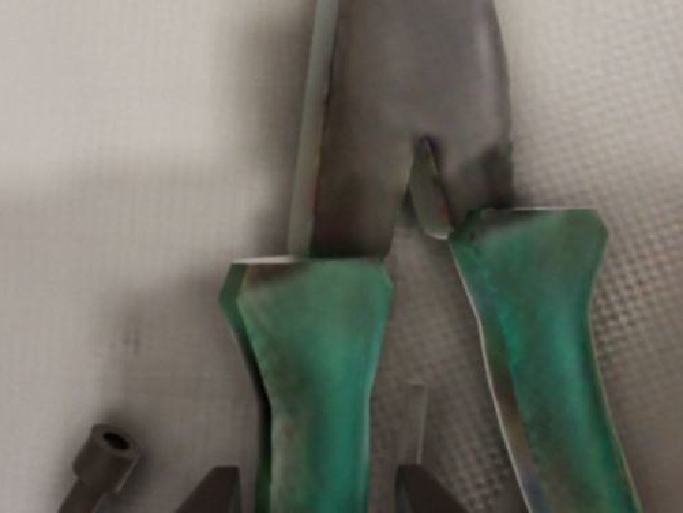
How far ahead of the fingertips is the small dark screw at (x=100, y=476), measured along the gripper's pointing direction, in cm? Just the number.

1.2

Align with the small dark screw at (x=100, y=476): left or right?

left

